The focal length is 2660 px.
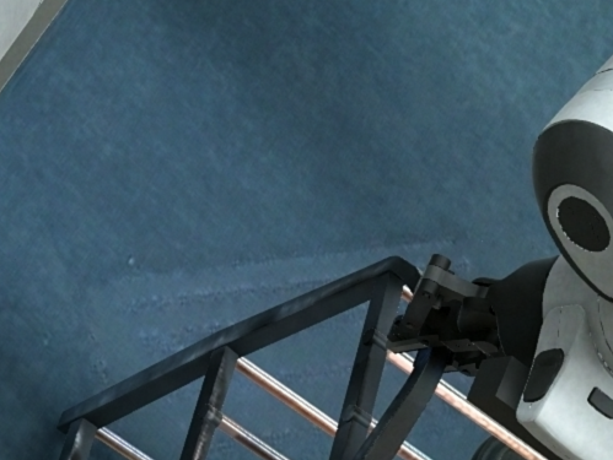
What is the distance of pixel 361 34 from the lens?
7.488 ft

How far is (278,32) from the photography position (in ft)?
7.260

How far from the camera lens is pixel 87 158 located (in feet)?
6.634

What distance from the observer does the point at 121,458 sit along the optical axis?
1.943 meters

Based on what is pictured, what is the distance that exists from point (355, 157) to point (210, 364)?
19.33 inches

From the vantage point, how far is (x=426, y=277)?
4.889 ft

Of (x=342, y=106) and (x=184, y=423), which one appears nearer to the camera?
(x=184, y=423)

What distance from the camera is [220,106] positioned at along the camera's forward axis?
7.013 ft

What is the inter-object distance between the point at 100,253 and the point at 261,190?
0.188m

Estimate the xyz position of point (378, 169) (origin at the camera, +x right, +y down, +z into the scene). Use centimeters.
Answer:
(6.1, -5.1, 223.8)

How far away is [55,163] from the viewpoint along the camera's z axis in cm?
199.9

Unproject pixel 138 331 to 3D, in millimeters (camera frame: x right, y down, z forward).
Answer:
(-127, 77, 1996)

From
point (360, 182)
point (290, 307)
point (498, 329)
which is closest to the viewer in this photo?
point (498, 329)

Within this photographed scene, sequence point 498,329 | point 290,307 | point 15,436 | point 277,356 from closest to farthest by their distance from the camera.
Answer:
point 498,329 → point 290,307 → point 15,436 → point 277,356

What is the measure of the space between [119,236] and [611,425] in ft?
2.251

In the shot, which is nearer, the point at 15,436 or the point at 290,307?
the point at 290,307

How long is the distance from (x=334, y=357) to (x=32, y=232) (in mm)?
297

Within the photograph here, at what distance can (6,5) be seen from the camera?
147.5 cm

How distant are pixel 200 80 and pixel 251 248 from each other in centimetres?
14.4

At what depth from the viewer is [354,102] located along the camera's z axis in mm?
2246

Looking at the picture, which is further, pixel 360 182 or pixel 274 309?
pixel 360 182

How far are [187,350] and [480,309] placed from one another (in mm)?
369

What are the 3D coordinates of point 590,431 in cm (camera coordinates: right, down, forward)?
(15.0, 10.6, 140.4)
